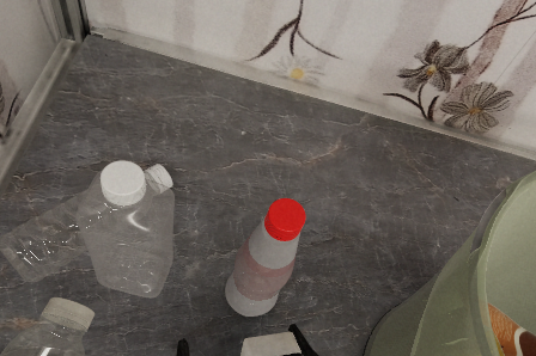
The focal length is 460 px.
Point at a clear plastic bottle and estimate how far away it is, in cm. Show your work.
Pixel: (26, 252)
Edges: (40, 215), (68, 262)
Apparent size = sqrt((68 - 40)^2 + (262 - 215)^2) = 55 px
Physical size: about 5.2 cm
Depth = focal length * physical size / apparent size = 460 * 5.2 / 55 = 43.5 cm
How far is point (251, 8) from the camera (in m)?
0.62
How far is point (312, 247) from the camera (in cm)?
57.0
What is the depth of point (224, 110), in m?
0.63
